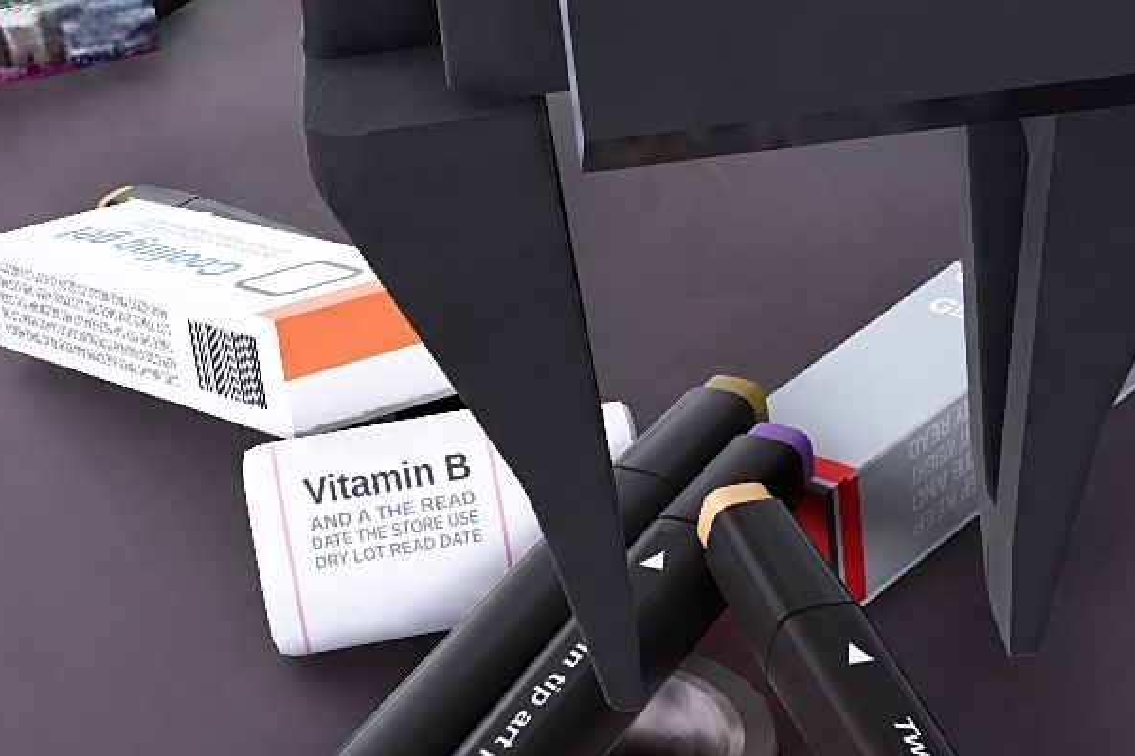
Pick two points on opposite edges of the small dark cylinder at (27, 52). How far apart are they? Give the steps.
True size ≈ 1.6 cm
Edge pixels: (16, 6), (34, 81)
Apparent size = sqrt((34 - 16)^2 + (81 - 6)^2) = 77 px
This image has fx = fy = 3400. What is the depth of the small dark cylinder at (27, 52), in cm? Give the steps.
Distance from the camera = focal length * true size / apparent size = 3400 * 1.6 / 77 = 70.6 cm
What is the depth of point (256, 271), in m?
0.572
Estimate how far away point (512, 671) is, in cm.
48.5
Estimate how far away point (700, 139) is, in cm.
22.1
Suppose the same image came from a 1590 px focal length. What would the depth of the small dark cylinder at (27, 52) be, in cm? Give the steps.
Distance from the camera = focal length * true size / apparent size = 1590 * 1.6 / 77 = 33.0 cm
